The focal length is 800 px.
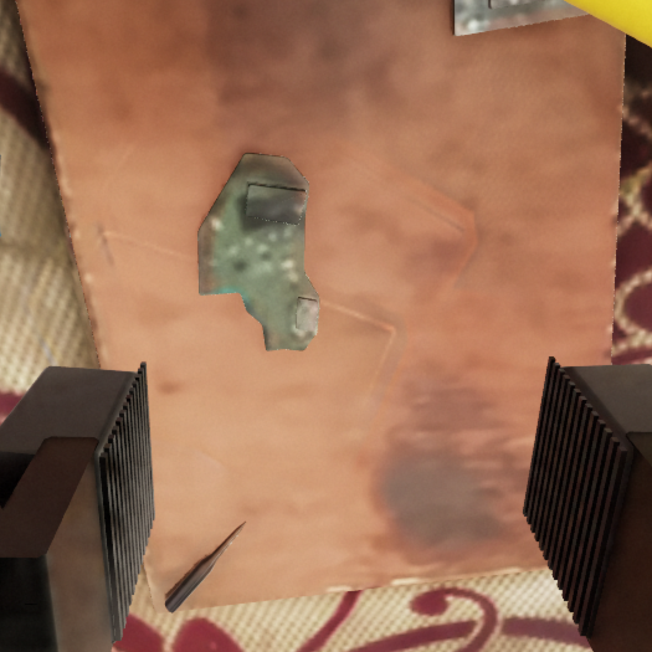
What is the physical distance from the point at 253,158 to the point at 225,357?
4.3cm

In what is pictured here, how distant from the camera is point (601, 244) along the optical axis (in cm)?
16.9

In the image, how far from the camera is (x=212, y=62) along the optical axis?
6.06 inches

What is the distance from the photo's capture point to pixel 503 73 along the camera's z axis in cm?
15.8

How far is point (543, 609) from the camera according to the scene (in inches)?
8.41

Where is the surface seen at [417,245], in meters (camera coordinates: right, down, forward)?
(0.019, -0.016, 0.167)

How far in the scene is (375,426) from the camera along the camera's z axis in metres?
0.18

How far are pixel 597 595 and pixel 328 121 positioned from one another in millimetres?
117

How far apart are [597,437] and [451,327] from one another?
0.11 m

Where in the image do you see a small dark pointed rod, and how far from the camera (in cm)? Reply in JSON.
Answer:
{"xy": [178, 600], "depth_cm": 18.7}

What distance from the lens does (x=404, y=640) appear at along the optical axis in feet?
0.71

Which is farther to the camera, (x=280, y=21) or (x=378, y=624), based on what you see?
(x=378, y=624)

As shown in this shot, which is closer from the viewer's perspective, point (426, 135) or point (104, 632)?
point (104, 632)

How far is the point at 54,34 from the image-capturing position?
0.495 feet

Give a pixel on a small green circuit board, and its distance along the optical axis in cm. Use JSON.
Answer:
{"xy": [240, 255], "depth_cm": 16.4}

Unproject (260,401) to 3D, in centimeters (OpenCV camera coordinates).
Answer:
(-1.5, 1.7, 17.6)

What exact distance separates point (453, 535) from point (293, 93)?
0.11 metres

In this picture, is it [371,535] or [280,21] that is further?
[371,535]

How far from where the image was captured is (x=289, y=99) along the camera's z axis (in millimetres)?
157
